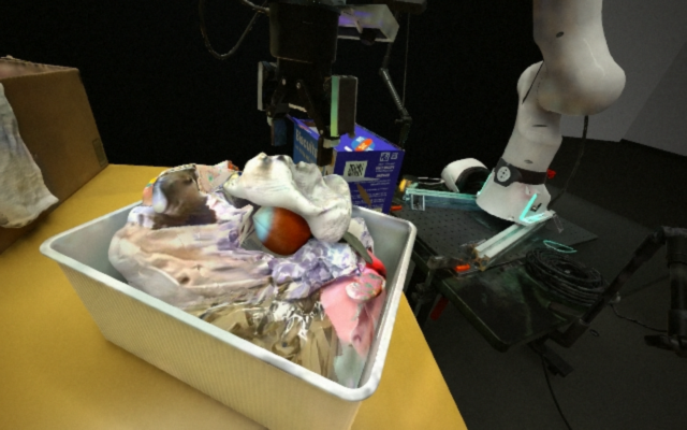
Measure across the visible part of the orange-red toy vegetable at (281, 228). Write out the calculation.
Actual span ≈ 7.4 cm
Edge pixels: (263, 206), (298, 249)
Span in pixels = √((298 − 263)² + (249 − 206)²) = 55 px
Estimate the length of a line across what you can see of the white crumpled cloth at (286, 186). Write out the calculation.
Actual span ≈ 15.7 cm
Edge pixels: (245, 165), (350, 219)
Span in pixels = √((350 − 245)² + (219 − 165)²) = 118 px
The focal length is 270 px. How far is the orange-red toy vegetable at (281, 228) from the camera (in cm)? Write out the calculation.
Depth = focal length × actual span ÷ span in pixels = 270 × 7.4 ÷ 55 = 36.3 cm
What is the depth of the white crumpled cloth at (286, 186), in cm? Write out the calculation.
Depth = focal length × actual span ÷ span in pixels = 270 × 15.7 ÷ 118 = 35.9 cm
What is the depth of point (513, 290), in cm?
58.1
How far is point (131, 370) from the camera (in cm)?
34.7
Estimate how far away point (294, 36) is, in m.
0.269
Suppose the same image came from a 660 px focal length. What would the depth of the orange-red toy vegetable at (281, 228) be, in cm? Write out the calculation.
Depth = focal length × actual span ÷ span in pixels = 660 × 7.4 ÷ 55 = 88.8 cm
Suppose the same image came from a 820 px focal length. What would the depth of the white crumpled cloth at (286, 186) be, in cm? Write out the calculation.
Depth = focal length × actual span ÷ span in pixels = 820 × 15.7 ÷ 118 = 109.1 cm
